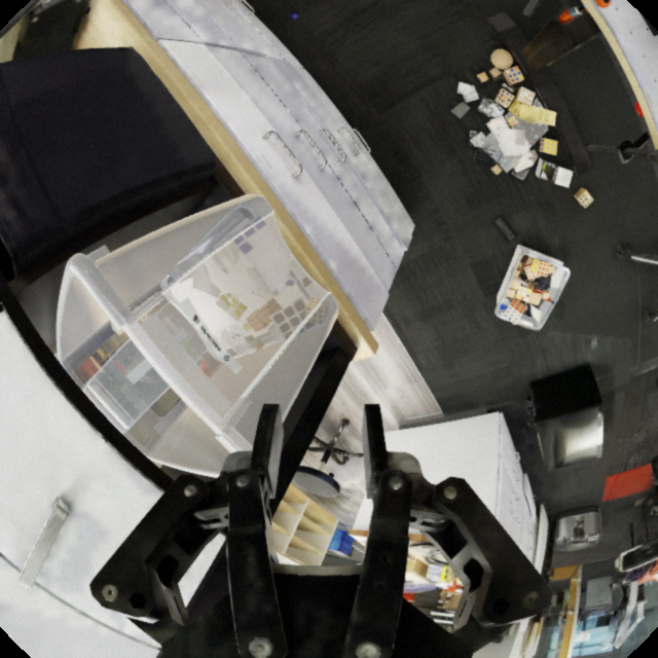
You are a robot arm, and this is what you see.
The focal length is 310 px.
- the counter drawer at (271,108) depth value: 57.3 cm
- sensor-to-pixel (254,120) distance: 49.8 cm
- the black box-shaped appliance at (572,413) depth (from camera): 109.7 cm
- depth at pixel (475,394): 163.8 cm
